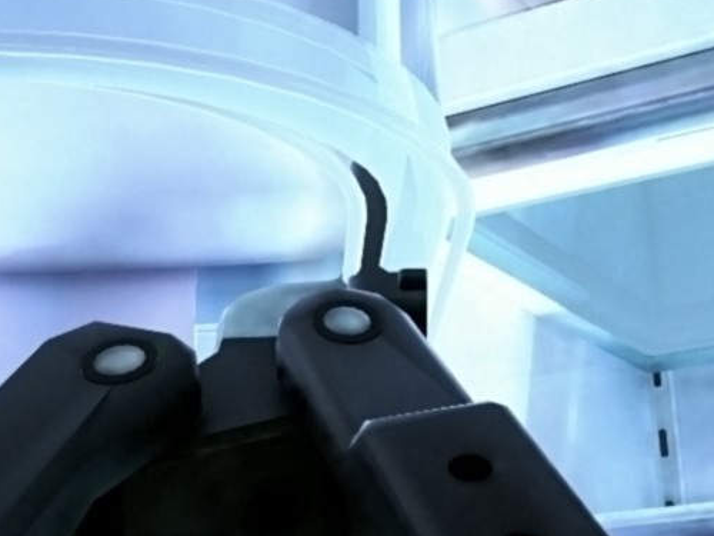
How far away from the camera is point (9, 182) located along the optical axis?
37.4 cm

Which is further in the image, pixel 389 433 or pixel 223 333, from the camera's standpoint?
pixel 223 333

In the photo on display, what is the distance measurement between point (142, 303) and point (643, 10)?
0.972ft

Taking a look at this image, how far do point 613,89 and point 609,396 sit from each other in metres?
0.392

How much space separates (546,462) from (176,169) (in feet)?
0.916

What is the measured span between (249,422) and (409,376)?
1.4cm

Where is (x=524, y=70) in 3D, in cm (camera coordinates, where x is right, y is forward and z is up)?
(7.5, 65.7, 8.8)

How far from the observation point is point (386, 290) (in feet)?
0.441

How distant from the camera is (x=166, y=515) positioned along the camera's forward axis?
119 mm

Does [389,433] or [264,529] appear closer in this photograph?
[389,433]

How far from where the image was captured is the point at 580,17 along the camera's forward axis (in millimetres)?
648

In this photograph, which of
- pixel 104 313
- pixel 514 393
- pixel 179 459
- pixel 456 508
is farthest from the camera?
pixel 514 393

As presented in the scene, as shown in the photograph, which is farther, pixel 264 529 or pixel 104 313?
pixel 104 313

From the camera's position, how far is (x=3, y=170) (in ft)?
1.201

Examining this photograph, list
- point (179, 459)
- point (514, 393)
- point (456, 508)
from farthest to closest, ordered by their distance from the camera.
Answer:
point (514, 393)
point (179, 459)
point (456, 508)

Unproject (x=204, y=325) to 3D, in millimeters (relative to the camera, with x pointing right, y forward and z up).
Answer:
(-45, 438, -17)

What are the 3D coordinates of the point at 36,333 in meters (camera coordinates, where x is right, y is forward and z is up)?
(-0.094, 0.436, -0.019)

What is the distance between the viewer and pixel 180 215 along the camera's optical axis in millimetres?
400

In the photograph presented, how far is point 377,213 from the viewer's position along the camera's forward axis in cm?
15.0

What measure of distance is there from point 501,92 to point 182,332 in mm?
273

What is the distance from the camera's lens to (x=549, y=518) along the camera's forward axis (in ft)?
0.302

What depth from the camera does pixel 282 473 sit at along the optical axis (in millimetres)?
122
